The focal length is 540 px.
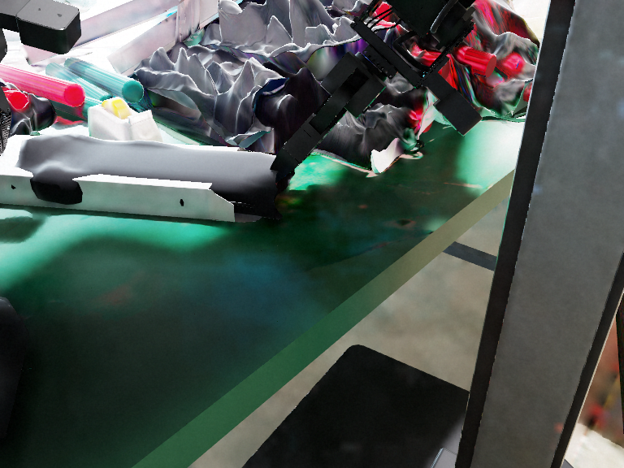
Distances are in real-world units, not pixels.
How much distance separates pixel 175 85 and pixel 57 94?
195 mm

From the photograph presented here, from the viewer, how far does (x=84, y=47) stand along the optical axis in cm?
124.3

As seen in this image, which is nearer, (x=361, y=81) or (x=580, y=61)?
(x=580, y=61)

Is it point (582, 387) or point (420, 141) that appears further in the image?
point (420, 141)

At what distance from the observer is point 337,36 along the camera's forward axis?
0.78 meters

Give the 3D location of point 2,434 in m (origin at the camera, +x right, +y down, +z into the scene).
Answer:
(-0.199, 0.129, 0.350)

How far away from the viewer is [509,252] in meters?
0.44

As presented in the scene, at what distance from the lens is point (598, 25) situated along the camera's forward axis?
335 millimetres

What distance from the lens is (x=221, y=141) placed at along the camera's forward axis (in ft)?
2.68

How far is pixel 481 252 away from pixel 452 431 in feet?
2.39

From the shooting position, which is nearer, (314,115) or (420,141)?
(314,115)

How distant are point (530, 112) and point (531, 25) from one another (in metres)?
0.86

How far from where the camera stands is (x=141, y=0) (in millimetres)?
925

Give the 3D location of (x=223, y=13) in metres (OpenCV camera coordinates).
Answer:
(-0.139, -0.345, 0.852)

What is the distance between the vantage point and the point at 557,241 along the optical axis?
1.337 feet

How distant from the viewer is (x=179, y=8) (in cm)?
93.4

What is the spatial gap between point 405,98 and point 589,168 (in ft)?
1.48

